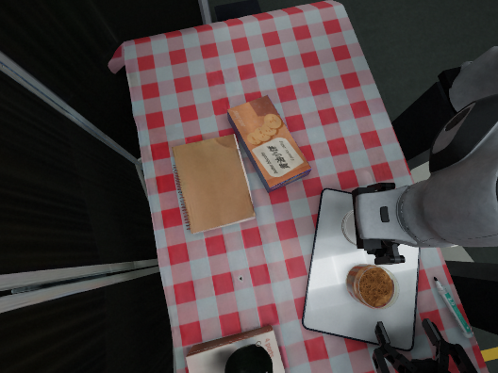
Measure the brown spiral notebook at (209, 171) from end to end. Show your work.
True size ≈ 20.8 cm
Edge pixels: (202, 140), (222, 226)
Size in pixels = sqrt((222 - 202)^2 + (226 - 140)^2) = 88 px
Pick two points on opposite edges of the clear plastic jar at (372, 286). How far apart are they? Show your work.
True size ≈ 8.7 cm
Edge pixels: (363, 305), (382, 266)
Size in pixels = sqrt((382 - 363)^2 + (305 - 266)^2) = 43 px
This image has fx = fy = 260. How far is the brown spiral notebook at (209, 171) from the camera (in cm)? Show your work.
Depth = focal length * true size / size in pixels = 260 * 20.8 / 88 = 61.5 cm
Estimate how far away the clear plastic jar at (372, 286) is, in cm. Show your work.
Depth = focal length * true size / size in pixels = 260 * 8.7 / 43 = 52.6 cm
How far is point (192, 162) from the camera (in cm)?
60.0
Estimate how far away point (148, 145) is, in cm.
62.1
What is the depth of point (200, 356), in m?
0.49
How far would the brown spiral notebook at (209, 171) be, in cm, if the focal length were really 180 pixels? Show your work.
Depth = focal length * true size / size in pixels = 180 * 20.8 / 88 = 42.5 cm
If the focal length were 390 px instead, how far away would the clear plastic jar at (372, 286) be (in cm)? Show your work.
Depth = focal length * true size / size in pixels = 390 * 8.7 / 43 = 78.9 cm
